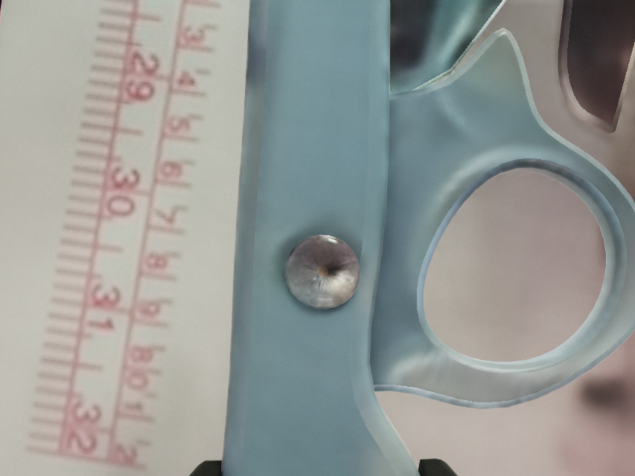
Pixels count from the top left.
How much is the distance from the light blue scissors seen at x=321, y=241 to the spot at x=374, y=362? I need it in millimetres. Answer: Roughly 16 millimeters in a straight line.
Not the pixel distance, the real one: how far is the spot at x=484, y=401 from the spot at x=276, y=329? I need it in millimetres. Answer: Just about 27 millimeters.
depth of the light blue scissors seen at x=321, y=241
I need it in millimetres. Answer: The light blue scissors seen at x=321, y=241 sits about 106 millimeters away.
